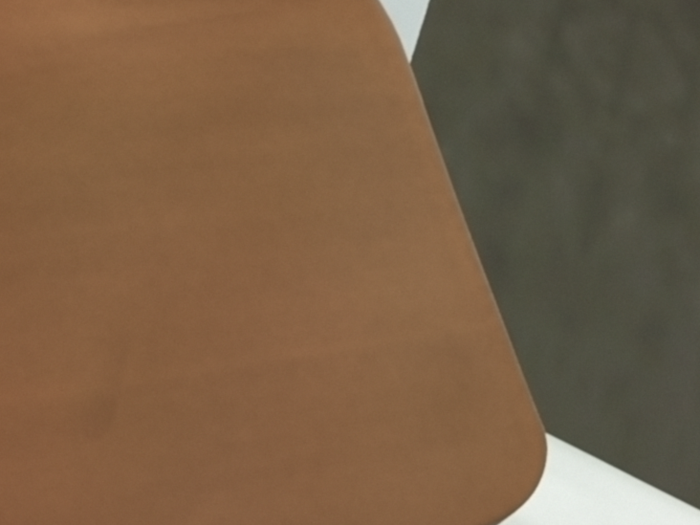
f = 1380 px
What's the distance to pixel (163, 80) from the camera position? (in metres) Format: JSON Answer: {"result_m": 0.186}
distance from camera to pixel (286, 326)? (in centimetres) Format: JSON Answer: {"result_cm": 17.9}
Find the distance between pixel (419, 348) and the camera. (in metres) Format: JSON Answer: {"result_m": 0.186}
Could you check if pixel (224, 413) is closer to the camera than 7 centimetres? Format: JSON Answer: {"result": false}
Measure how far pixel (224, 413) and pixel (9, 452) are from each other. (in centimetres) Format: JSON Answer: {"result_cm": 2.7}
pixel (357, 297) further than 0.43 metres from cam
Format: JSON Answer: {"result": false}
